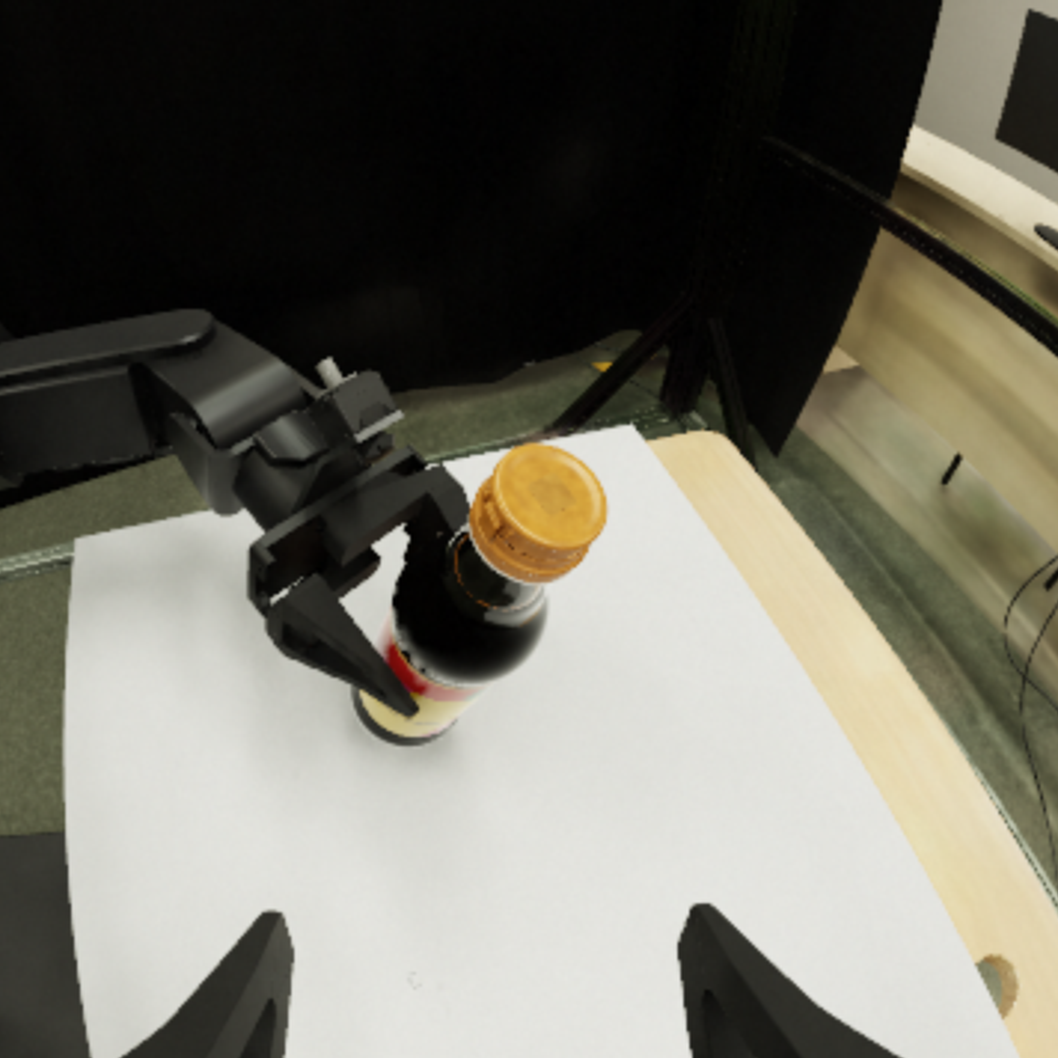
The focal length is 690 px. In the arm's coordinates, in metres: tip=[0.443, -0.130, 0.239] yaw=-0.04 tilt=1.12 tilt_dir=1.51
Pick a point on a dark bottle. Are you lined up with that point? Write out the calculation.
Dark bottle: at (512, 545)
Spot straight below the gripper: (455, 997)
Offset right in the picture ~ 0.013 m
Offset up in the picture ~ 0.121 m
Picture right, in the arm's axes = (cos(yaw), sin(yaw)) = (cos(-0.04), sin(-0.04)) = (0.999, -0.040)
Picture up, in the arm's axes = (-sin(yaw), cos(yaw)) = (0.040, 0.999)
Move = offset right * picture right + offset up * picture up = 0.013 * (0.999, -0.040) + 0.121 * (0.040, 0.999) = (0.018, 0.120) m
Target = tip + move = (0.443, -0.130) + (0.018, 0.120) = (0.461, -0.010) m
Length of the move = sqrt(0.018**2 + 0.120**2) = 0.121 m
Lined up (within 0.02 m)? 0.121 >= 0.02, so no
